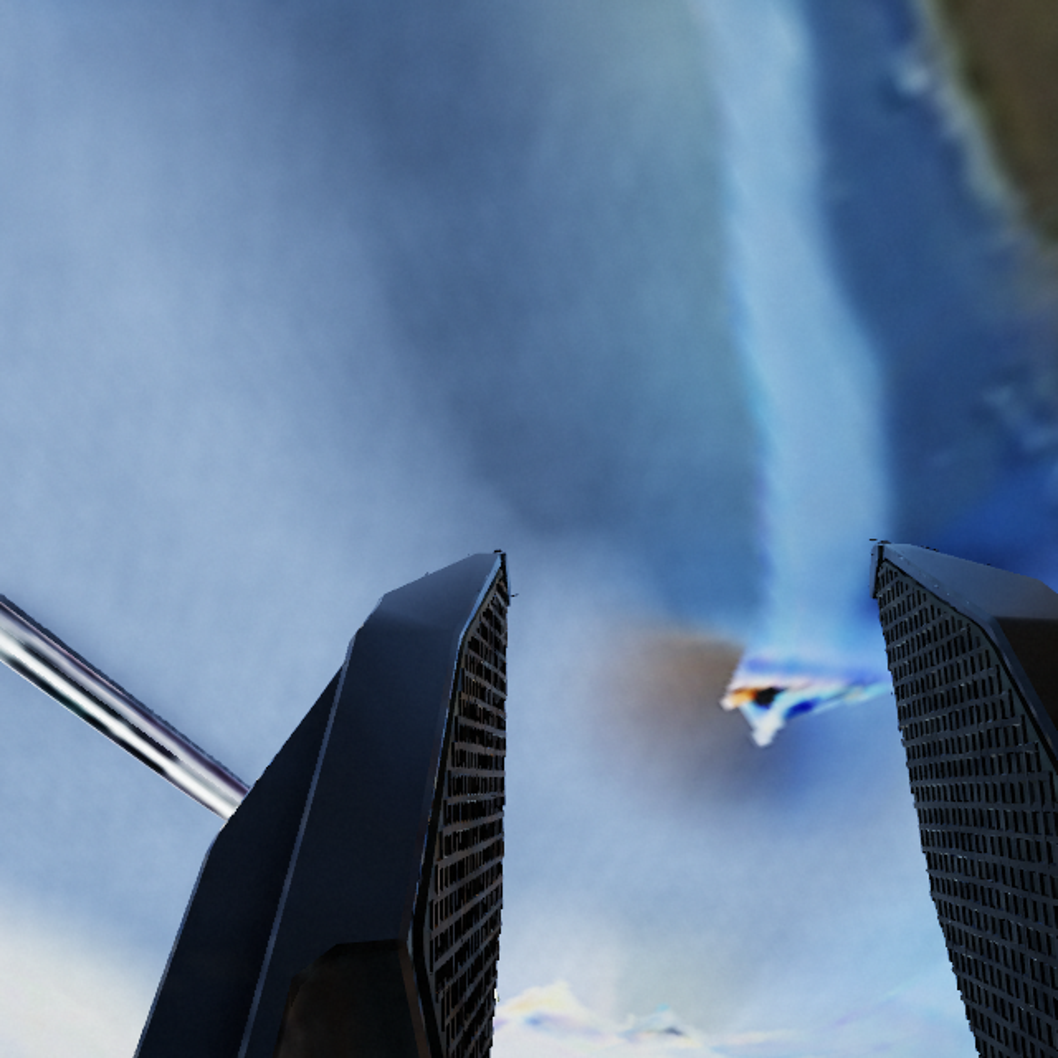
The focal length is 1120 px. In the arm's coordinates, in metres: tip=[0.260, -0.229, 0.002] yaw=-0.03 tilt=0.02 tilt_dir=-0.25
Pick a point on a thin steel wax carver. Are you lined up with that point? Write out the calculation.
Thin steel wax carver: pixel (73, 690)
Going straight down, the gripper lands at: (654, 448)
Gap right in the picture ≈ -0.072 m
Gap up in the picture ≈ -0.029 m
Picture right, in the arm's axes = (cos(yaw), sin(yaw)) = (cos(-0.03), sin(-0.03)) = (1.000, -0.030)
Picture up, in the arm's axes = (-sin(yaw), cos(yaw)) = (0.030, 1.000)
Move = gap right * picture right + gap up * picture up = -0.072 * (1.000, -0.030) + (-0.029) * (0.030, 1.000) = (-0.073, -0.027) m
New position = tip + move = (0.260, -0.229) + (-0.073, -0.027) = (0.187, -0.256) m
Length of the move = sqrt((-0.073)^2 + (-0.027)^2) = 0.078 m
Lined up (within 0.02 m)? 0.078 >= 0.02, so no
